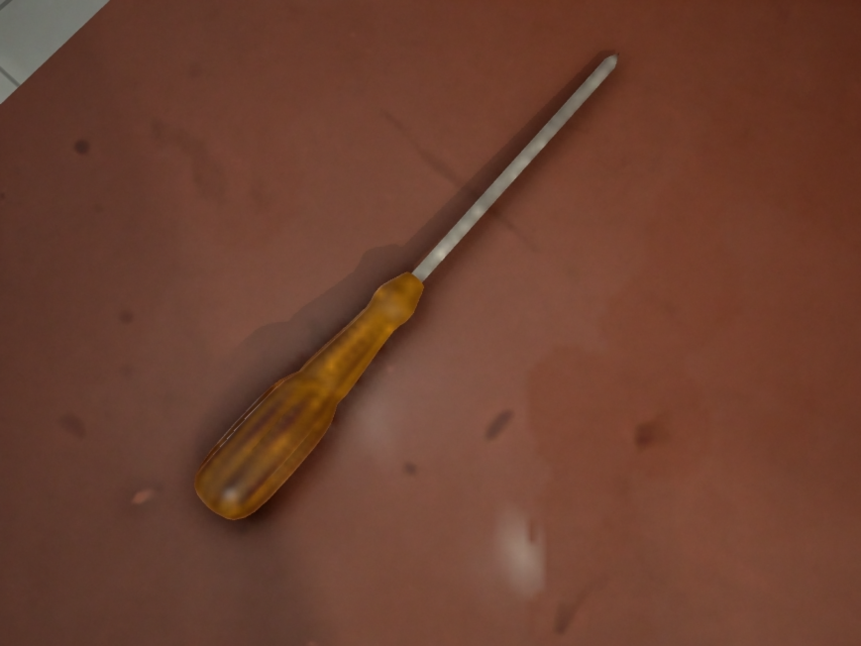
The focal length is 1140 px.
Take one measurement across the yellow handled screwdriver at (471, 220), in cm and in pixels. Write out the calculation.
True size ≈ 21.4 cm
Endpoints: (209, 507), (616, 63)
Size in pixels = √((616 - 209)² + (507 - 63)²) = 602 px
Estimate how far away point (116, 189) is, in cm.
41.0
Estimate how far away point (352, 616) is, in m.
0.368
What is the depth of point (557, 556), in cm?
37.4
